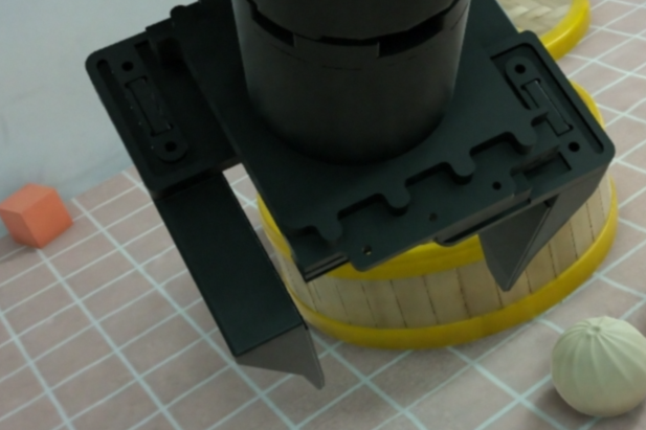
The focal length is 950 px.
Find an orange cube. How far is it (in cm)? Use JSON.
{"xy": [43, 219], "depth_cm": 74.0}
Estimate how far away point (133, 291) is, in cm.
66.2
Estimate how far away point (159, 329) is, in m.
0.619
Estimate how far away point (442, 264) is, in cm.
50.4
